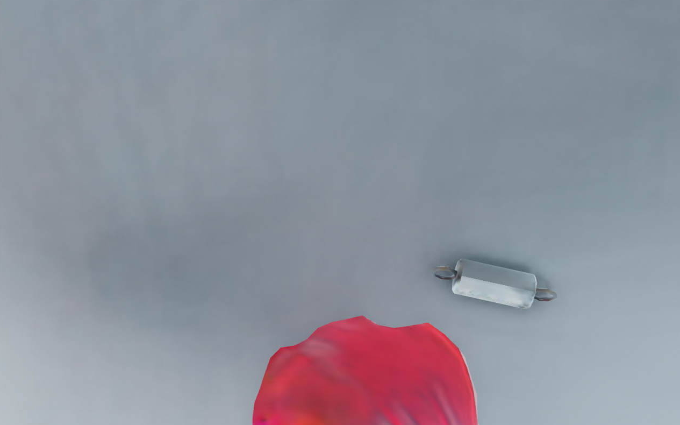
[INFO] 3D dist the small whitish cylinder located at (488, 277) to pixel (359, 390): 5.3 cm
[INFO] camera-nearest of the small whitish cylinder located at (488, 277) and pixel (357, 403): Pixel (357, 403)
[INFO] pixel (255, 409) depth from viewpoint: 11.9 cm
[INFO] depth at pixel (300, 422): 12.0 cm
